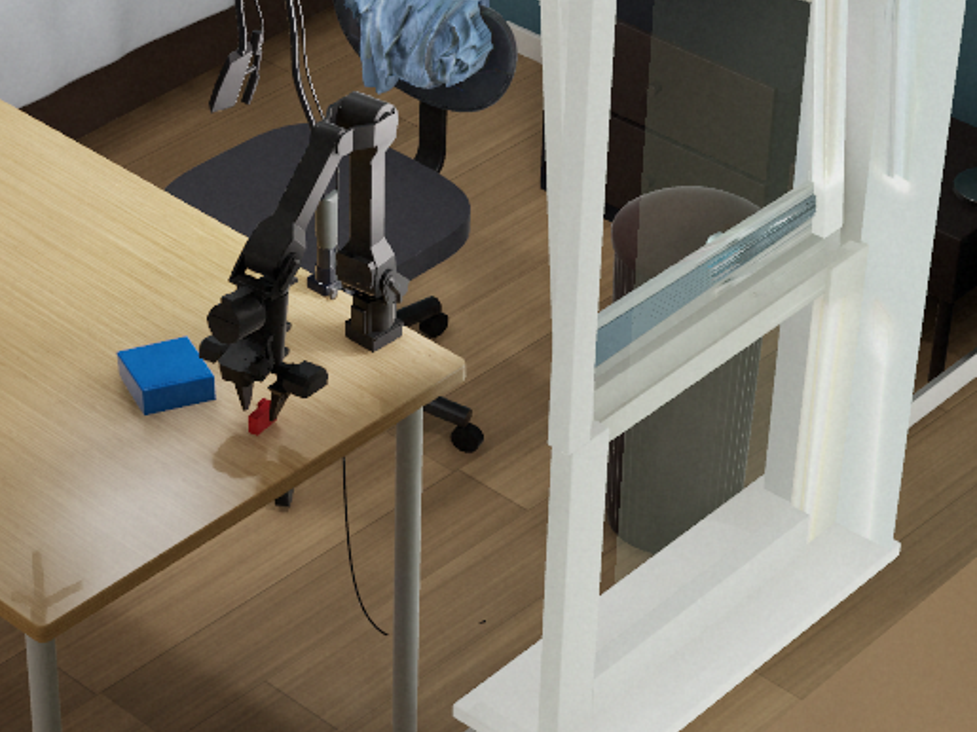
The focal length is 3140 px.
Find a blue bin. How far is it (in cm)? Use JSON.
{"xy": [162, 382], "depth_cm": 448.8}
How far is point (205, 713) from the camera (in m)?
5.093
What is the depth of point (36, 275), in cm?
478.4
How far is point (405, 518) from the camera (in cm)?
476.2
